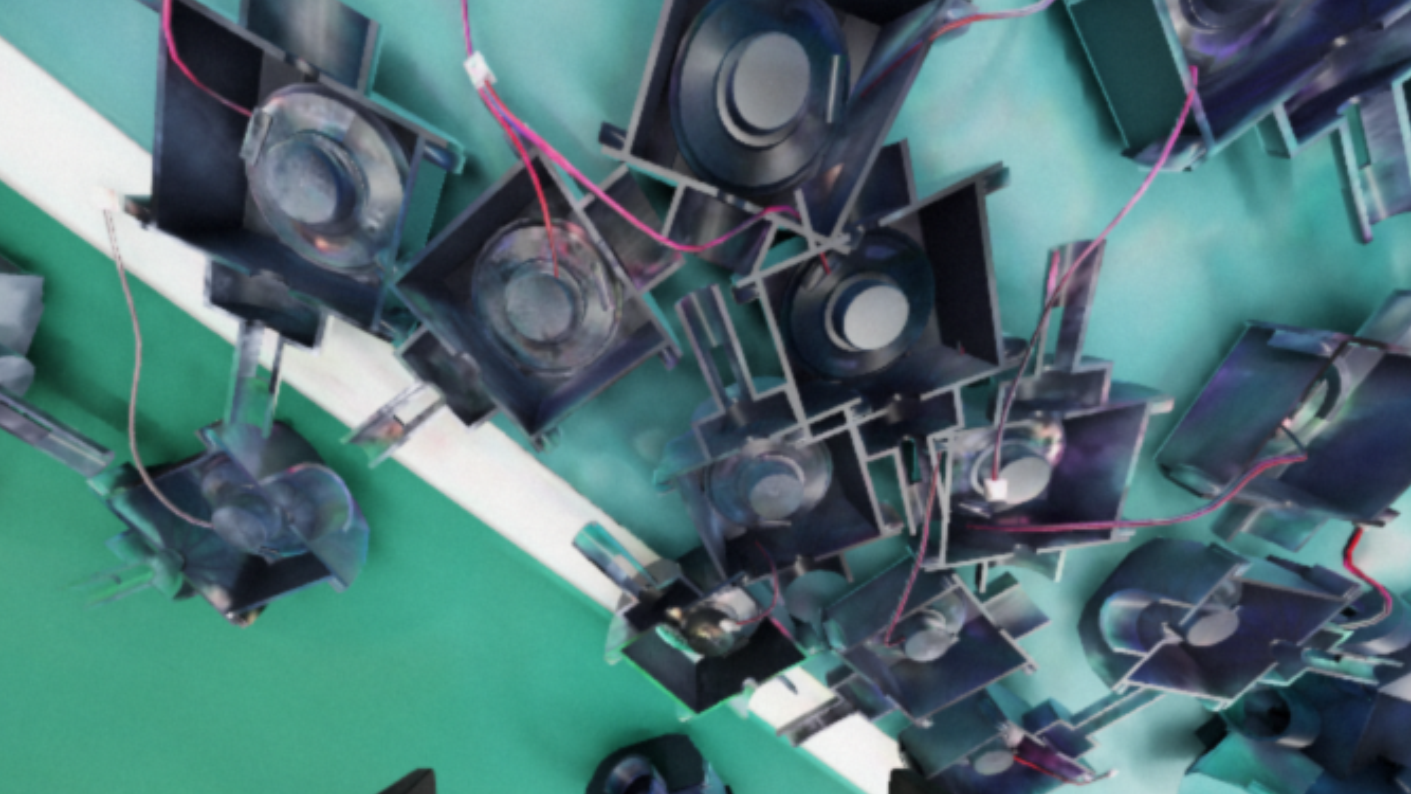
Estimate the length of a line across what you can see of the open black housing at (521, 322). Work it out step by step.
Real size ≈ 7.0 cm
Edge pixels: (395, 263), (628, 372)
Apparent size = √((628 − 395)² + (372 − 263)²) = 257 px
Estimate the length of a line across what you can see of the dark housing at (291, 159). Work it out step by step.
Real size ≈ 7.6 cm
Edge pixels: (143, 230), (403, 107)
Apparent size = √((403 − 143)² + (230 − 107)²) = 288 px
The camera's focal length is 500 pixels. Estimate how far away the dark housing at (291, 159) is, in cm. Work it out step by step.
Depth = focal length × real size ÷ apparent size = 500 × 7.6 ÷ 288 = 13.2 cm
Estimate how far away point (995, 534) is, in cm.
18.8
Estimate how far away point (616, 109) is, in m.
0.144
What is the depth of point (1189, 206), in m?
0.154
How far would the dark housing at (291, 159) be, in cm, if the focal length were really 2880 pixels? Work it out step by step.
Depth = focal length × real size ÷ apparent size = 2880 × 7.6 ÷ 288 = 76.0 cm
